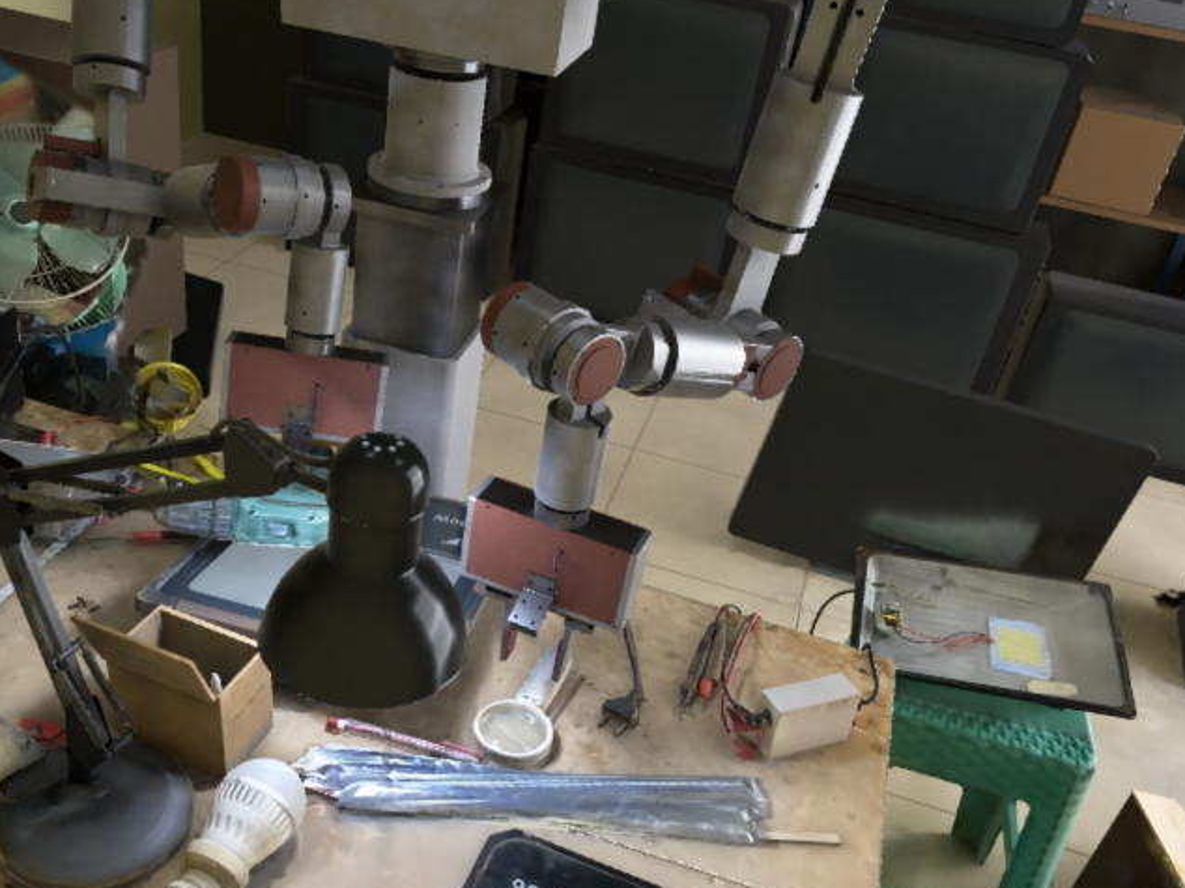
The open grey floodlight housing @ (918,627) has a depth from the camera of 63.7 in.
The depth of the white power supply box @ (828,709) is 42.5 in.
